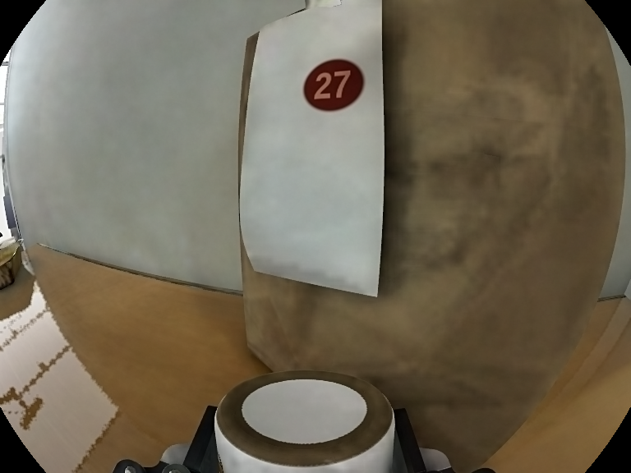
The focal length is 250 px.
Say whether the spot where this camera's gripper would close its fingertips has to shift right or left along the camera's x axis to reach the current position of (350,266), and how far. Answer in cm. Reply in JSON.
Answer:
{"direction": "right", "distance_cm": 2.2}

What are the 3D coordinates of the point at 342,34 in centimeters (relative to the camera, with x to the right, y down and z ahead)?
(1.3, -9.5, 8.9)

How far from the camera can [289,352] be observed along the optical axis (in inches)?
7.48

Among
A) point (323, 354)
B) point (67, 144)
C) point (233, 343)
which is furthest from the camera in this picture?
point (67, 144)

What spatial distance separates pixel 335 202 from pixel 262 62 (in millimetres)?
96

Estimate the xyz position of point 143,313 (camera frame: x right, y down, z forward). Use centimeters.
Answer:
(-25.9, 11.6, 29.7)

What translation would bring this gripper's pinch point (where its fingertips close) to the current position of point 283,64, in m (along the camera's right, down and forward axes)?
(-0.013, -0.182, 0.004)

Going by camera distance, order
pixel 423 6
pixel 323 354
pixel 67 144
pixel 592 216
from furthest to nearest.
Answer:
pixel 67 144
pixel 323 354
pixel 423 6
pixel 592 216

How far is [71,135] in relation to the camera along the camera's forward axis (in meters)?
0.325

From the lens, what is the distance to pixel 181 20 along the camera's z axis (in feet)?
0.737

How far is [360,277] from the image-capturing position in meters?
0.118

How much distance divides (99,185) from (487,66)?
1.894 ft

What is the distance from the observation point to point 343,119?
10.1cm

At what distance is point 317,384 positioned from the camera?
105mm

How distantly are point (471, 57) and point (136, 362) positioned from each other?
383mm

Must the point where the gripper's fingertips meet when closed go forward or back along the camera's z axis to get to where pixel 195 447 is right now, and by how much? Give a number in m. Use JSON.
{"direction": "back", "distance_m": 0.040}

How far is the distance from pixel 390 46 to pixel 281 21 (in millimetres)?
68

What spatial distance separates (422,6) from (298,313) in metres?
0.210

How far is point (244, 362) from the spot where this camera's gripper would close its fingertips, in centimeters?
16.1

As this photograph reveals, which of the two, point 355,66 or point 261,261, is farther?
point 261,261

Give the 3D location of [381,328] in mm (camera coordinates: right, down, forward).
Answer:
(36, 51, 127)

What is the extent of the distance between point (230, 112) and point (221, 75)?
0.181 ft

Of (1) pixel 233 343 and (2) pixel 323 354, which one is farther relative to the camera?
(1) pixel 233 343

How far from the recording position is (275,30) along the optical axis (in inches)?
4.32

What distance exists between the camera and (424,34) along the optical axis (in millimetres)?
78

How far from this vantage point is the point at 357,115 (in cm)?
9.7

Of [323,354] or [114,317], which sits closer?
[323,354]
